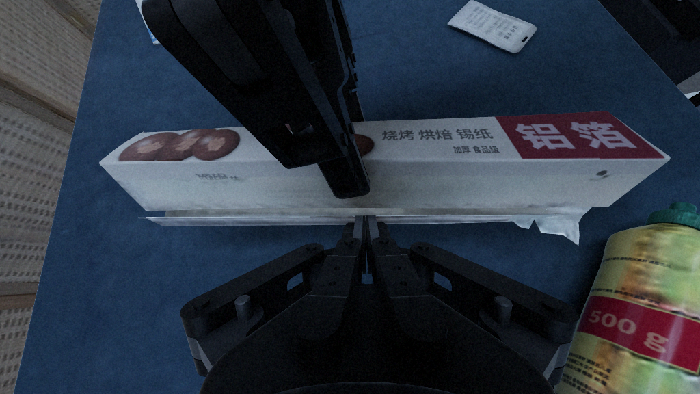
In terms of distance to the camera, between the long white box at <422, 185> and point <402, 35> the larger belongs to point <402, 35>.
Of the two, the white card at <478, 14> and point <431, 344>, the one nearest the camera is point <431, 344>.
Checking point <373, 85> against point <451, 334>, the farther from the camera turns out to be point <373, 85>.
